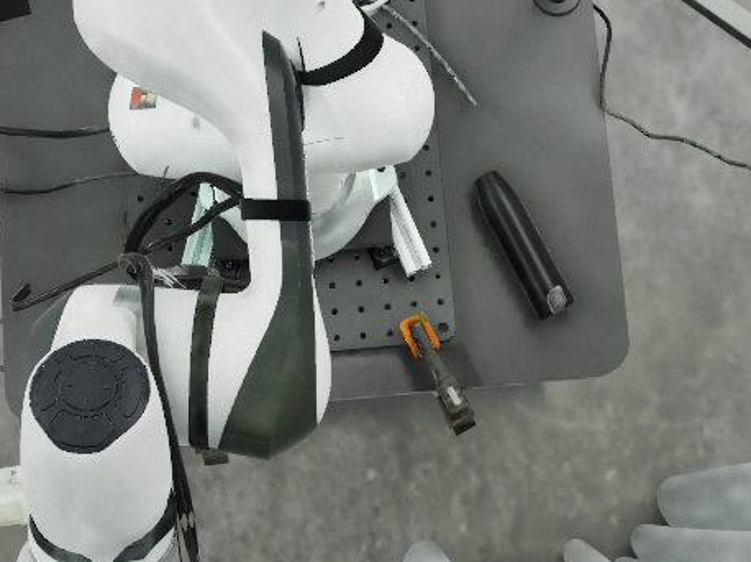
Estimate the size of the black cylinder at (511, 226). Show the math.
Actual size ≈ 15.4 cm
Edge pixels: (483, 175), (559, 312)
Size in pixels = √((559 − 483)² + (312 − 175)²) = 157 px
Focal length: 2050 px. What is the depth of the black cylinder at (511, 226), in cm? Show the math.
Depth = focal length × actual size / size in pixels = 2050 × 15.4 / 157 = 201.1 cm
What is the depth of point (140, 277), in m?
1.233
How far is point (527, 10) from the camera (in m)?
2.055
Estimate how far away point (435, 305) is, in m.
1.964
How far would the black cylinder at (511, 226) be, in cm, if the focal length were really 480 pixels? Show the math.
Depth = focal length × actual size / size in pixels = 480 × 15.4 / 157 = 47.1 cm
